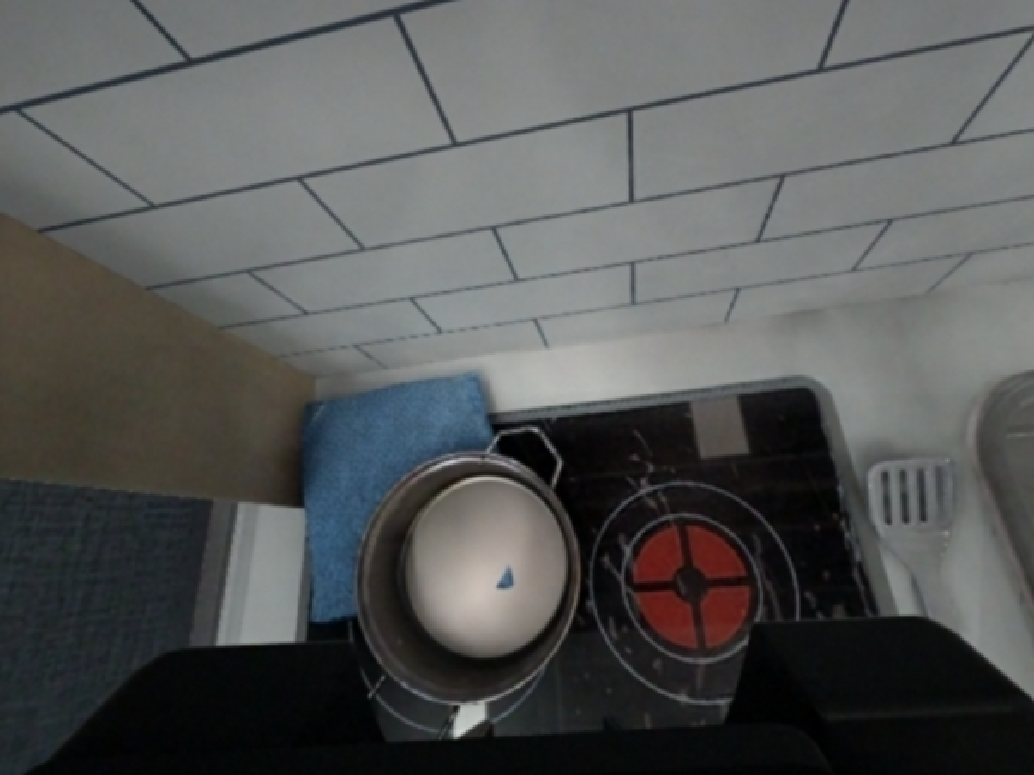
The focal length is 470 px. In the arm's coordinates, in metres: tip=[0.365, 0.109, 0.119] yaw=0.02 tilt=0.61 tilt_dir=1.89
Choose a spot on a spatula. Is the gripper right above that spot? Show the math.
Spatula: pixel (931, 540)
Spot straight below the gripper: (581, 662)
Offset right in the picture ~ 0.156 m
Offset up in the picture ~ 0.046 m
Picture right, in the arm's axes = (cos(yaw), sin(yaw)) = (cos(0.02), sin(0.02)) = (1.000, 0.020)
Picture up, in the arm's axes = (-sin(yaw), cos(yaw)) = (-0.020, 1.000)
Move = offset right * picture right + offset up * picture up = 0.156 * (1.000, 0.020) + 0.046 * (-0.020, 1.000) = (0.155, 0.049) m
New position = tip + move = (0.365, 0.109) + (0.155, 0.049) = (0.520, 0.158) m
Length of the move = sqrt(0.155**2 + 0.049**2) = 0.163 m
Lined up (within 0.02 m)? 0.163 >= 0.02, so no
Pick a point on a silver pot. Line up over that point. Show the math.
Silver pot: pixel (400, 595)
Spot straight below the gripper: (581, 662)
Offset right in the picture ~ -0.085 m
Offset up in the picture ~ 0.030 m
Picture right, in the arm's axes = (cos(yaw), sin(yaw)) = (cos(0.02), sin(0.02)) = (1.000, 0.020)
Picture up, in the arm's axes = (-sin(yaw), cos(yaw)) = (-0.020, 1.000)
Move = offset right * picture right + offset up * picture up = -0.085 * (1.000, 0.020) + 0.030 * (-0.020, 1.000) = (-0.086, 0.028) m
New position = tip + move = (0.365, 0.109) + (-0.086, 0.028) = (0.279, 0.137) m
Length of the move = sqrt((-0.086)**2 + 0.028**2) = 0.090 m
Already lined up (within 0.02 m)? 0.090 >= 0.02, so no
